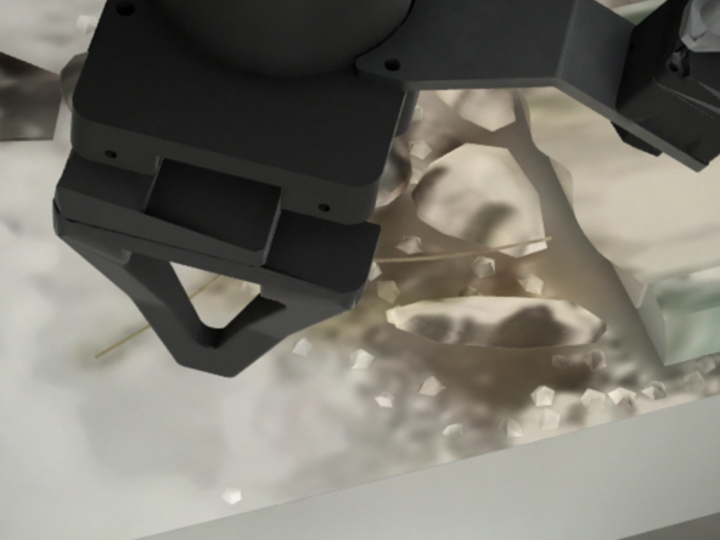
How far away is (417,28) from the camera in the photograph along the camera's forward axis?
59.1cm

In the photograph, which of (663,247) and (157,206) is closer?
(157,206)

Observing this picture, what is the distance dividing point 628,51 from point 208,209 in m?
0.10

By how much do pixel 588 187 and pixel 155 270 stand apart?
0.616ft

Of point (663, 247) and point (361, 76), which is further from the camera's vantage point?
point (663, 247)

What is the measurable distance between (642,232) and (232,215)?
21.0 centimetres

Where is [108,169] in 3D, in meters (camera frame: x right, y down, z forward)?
(-0.052, -0.021, 0.585)

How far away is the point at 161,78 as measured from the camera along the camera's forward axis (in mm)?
579

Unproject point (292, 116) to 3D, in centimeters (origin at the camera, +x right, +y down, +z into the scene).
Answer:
(-1.4, -3.1, 57.8)

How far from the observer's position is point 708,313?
2.496 ft

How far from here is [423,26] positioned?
1.940ft

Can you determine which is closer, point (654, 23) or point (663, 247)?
point (654, 23)

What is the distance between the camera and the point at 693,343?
0.76 m

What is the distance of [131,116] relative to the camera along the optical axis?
22.56 inches

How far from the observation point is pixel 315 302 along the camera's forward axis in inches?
23.41

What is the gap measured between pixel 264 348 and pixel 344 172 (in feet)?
0.26

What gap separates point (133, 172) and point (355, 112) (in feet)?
0.16

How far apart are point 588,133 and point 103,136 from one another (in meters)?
0.24

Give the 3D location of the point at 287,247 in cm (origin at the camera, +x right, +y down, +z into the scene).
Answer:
(-1.5, -0.5, 59.4)

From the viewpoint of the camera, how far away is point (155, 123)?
572 millimetres

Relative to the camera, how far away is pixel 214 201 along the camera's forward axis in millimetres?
591
